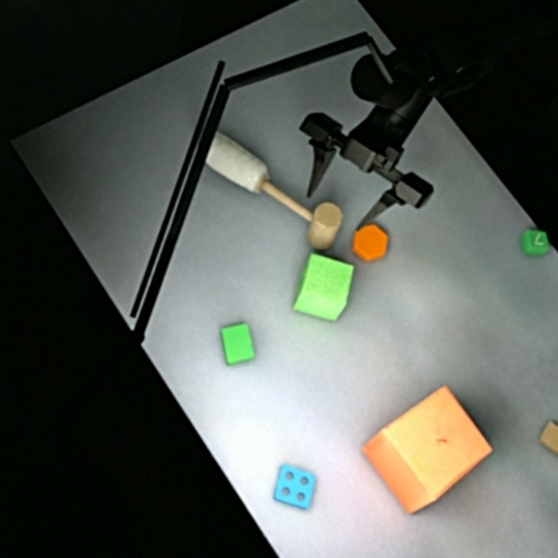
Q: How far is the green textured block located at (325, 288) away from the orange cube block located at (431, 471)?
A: roughly 0.9 feet
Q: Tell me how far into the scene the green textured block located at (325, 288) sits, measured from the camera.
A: roughly 4.0 feet
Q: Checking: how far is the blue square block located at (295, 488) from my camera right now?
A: roughly 3.8 feet
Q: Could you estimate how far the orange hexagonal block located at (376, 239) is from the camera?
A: roughly 4.3 feet
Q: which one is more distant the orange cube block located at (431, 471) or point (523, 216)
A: point (523, 216)
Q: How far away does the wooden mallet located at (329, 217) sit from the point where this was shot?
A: roughly 4.1 feet
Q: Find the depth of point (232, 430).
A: roughly 3.9 feet
